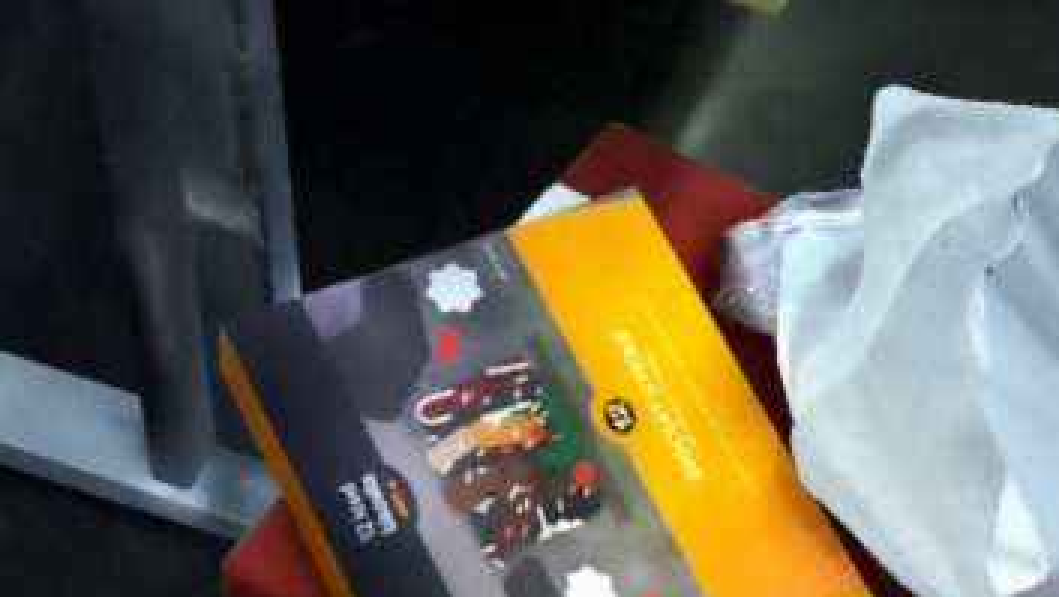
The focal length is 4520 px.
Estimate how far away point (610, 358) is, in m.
2.505
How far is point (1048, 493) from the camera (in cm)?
229.7
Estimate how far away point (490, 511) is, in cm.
244.2
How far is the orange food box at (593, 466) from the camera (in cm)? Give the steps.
Real size ≈ 26.2 cm
Edges: (333, 593), (751, 390)
Apparent size = √((751 - 333)² + (593 - 390)²) = 465 px
Distance = focal length × real size / apparent size = 4520 × 26.2 / 465 = 254.7 cm
